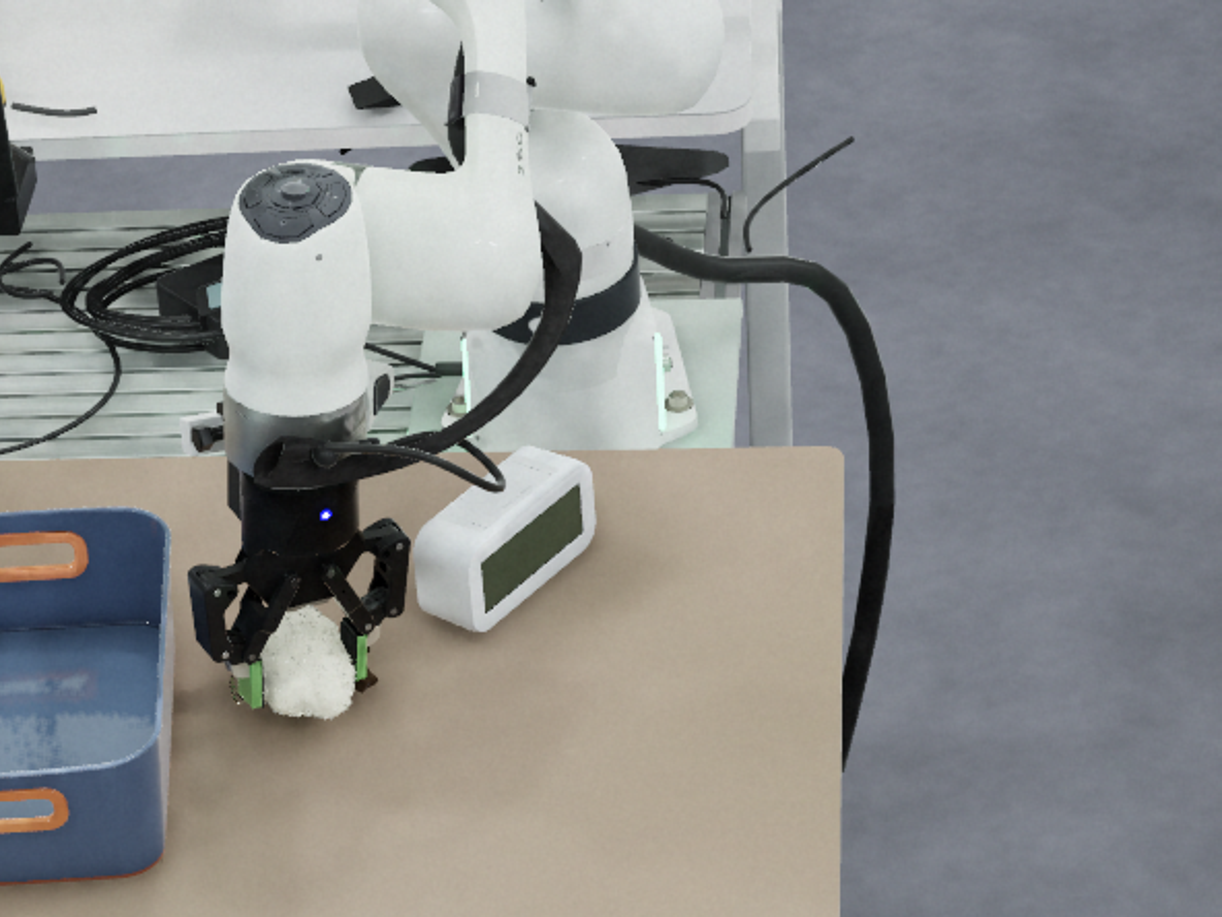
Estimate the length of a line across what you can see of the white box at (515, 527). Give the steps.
True size ≈ 14.6 cm
Edges: (420, 607), (588, 467)
Apparent size = sqrt((588 - 420)^2 + (607 - 467)^2) = 219 px
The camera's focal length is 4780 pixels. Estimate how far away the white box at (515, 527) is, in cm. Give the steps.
Depth = focal length * true size / apparent size = 4780 * 14.6 / 219 = 318.7 cm
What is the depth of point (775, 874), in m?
2.882
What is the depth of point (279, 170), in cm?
286.7
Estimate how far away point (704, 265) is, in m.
3.550
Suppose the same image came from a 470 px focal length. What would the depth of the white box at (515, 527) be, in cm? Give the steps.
Depth = focal length * true size / apparent size = 470 * 14.6 / 219 = 31.3 cm
